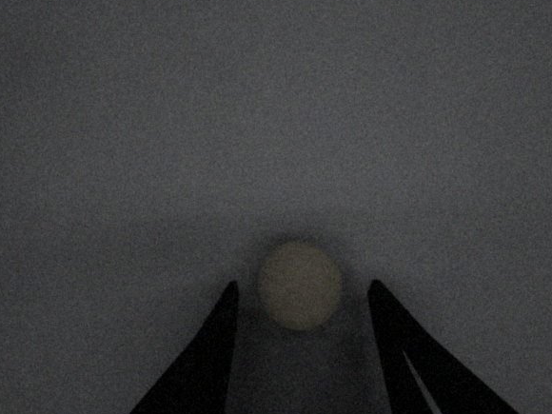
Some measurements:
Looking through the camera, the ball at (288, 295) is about 3.7 in away.
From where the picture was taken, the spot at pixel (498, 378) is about 4.7 in away.
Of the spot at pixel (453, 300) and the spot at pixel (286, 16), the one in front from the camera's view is the spot at pixel (453, 300).
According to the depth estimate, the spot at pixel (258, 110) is 6.0 in from the camera.
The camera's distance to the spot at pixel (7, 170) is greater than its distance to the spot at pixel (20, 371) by 0.8 in.
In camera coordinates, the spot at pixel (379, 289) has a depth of 4.2 in.
